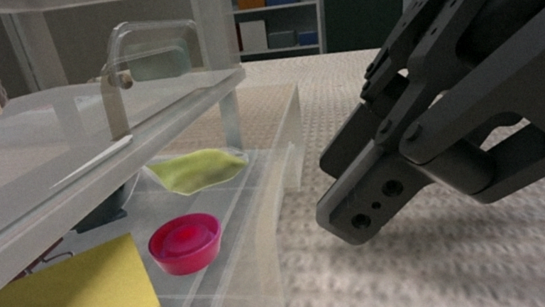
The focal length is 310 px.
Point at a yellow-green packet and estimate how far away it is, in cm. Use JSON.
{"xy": [207, 172], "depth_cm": 18.0}
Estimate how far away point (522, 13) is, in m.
0.08
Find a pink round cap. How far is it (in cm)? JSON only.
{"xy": [189, 253], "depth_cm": 12.4}
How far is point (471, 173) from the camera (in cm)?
7.3
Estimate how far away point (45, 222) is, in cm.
6.1
